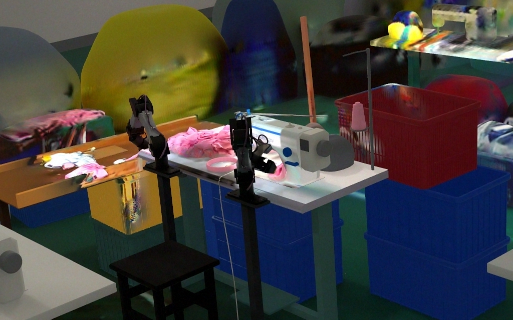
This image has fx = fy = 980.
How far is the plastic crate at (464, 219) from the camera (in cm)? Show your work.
Physical size ≈ 68.0 cm
Edge pixels: (367, 229), (506, 207)
Size in pixels = √((506 - 367)² + (229 - 207)²) = 141 px
Distance from the camera = focal length × physical size / size in pixels = 980 × 68.0 / 141 = 472.6 cm
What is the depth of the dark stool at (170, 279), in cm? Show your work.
Physical size ≈ 44.2 cm
Edge pixels: (117, 279), (214, 279)
Size in pixels = 214 - 117 = 97 px
Distance from the camera = focal length × physical size / size in pixels = 980 × 44.2 / 97 = 446.6 cm
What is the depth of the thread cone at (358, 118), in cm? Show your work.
Physical size ≈ 12.8 cm
Edge pixels: (358, 102), (358, 130)
Size in pixels = 130 - 102 = 28 px
Distance from the camera = focal length × physical size / size in pixels = 980 × 12.8 / 28 = 448.0 cm
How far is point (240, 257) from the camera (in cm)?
510.5
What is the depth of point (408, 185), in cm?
455.8
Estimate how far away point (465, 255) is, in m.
4.51
